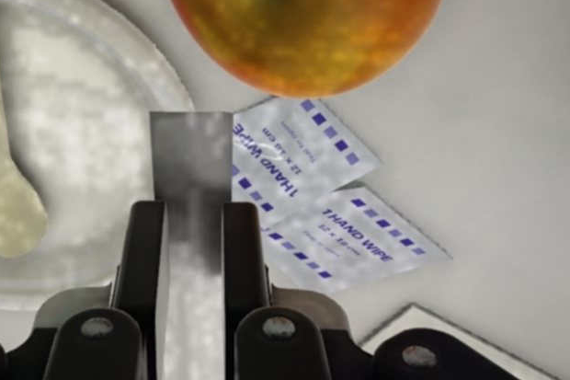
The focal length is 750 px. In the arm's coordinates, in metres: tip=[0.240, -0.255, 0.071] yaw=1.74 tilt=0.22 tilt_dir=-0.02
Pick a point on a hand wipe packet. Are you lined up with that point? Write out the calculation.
Hand wipe packet: at (357, 240)
Spot straight below the gripper: (211, 1)
Error right in the picture ≈ 0.057 m
Error up in the picture ≈ -0.099 m
Picture right, in the arm's axes = (cos(yaw), sin(yaw)) = (cos(1.74), sin(1.74)) = (-0.168, 0.986)
Picture up, in the arm's axes = (-sin(yaw), cos(yaw)) = (-0.986, -0.168)
Move = error right × picture right + error up × picture up = 0.057 × (-0.168, 0.986) + (-0.099) × (-0.986, -0.168) = (0.088, 0.073) m
Target = tip + move = (0.240, -0.255) + (0.088, 0.073) = (0.328, -0.182) m
Distance to move = √(0.088² + 0.073²) = 0.114 m
Lined up (within 0.02 m)? 0.114 ≥ 0.02, so no
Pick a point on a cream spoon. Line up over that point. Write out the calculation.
Cream spoon: at (4, 204)
Spot straight below the gripper: (211, 1)
Error right in the picture ≈ -0.080 m
Error up in the picture ≈ -0.084 m
Picture right, in the arm's axes = (cos(yaw), sin(yaw)) = (cos(1.74), sin(1.74)) = (-0.168, 0.986)
Picture up, in the arm's axes = (-sin(yaw), cos(yaw)) = (-0.986, -0.168)
Move = error right × picture right + error up × picture up = -0.080 × (-0.168, 0.986) + (-0.084) × (-0.986, -0.168) = (0.096, -0.065) m
Target = tip + move = (0.240, -0.255) + (0.096, -0.065) = (0.336, -0.320) m
Distance to move = √(0.096² + (-0.065)²) = 0.116 m
Lined up to begin with (within 0.02 m)? 0.116 ≥ 0.02, so no
